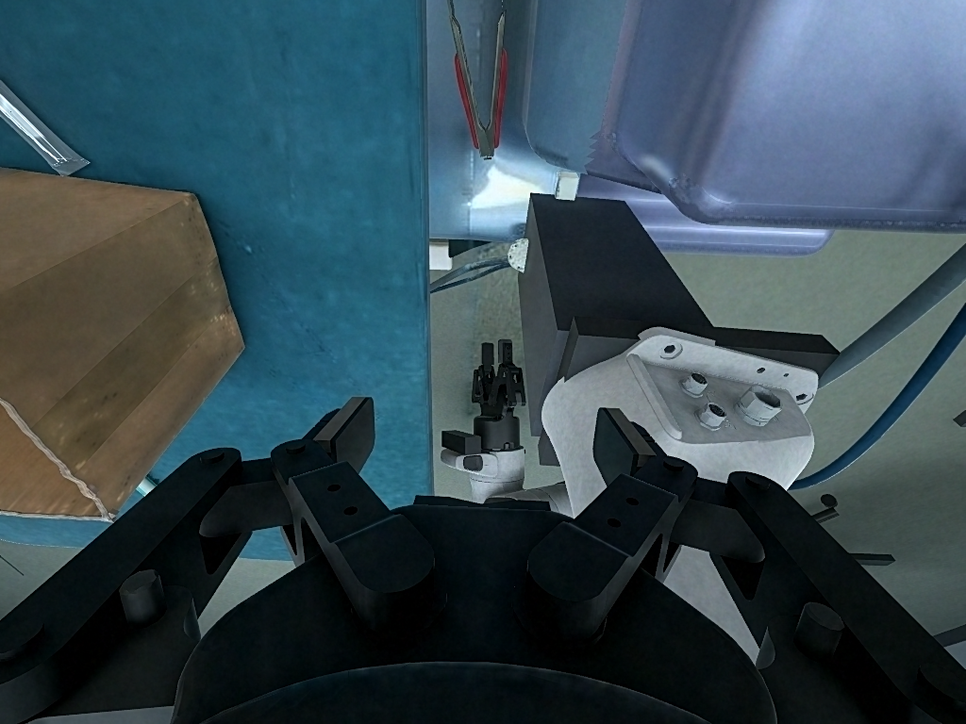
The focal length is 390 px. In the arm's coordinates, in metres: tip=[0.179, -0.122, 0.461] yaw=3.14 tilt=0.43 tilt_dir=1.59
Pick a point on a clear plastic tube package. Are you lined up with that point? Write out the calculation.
Clear plastic tube package: at (73, 161)
Where the gripper would land: (492, 141)
Error right in the image ≈ -0.251 m
Error up in the image ≈ 0.049 m (measured in the arm's xy plane; from this camera angle, the point appears below the landing spot)
Image right, in the arm's axes = (cos(yaw), sin(yaw)) = (cos(3.14), sin(3.14)) = (-1.000, 0.002)
Image up, in the arm's axes = (-sin(yaw), cos(yaw)) = (-0.002, -1.000)
Move = error right × image right + error up × image up = -0.251 × (-1.000, 0.002) + 0.049 × (-0.002, -1.000) = (0.251, -0.050) m
New position = tip + move = (0.179, -0.122) + (0.251, -0.050) = (0.430, -0.172) m
Length of the move = √(0.251² + (-0.050)²) = 0.256 m
Lined up (within 0.02 m)? 0.256 ≥ 0.02, so no
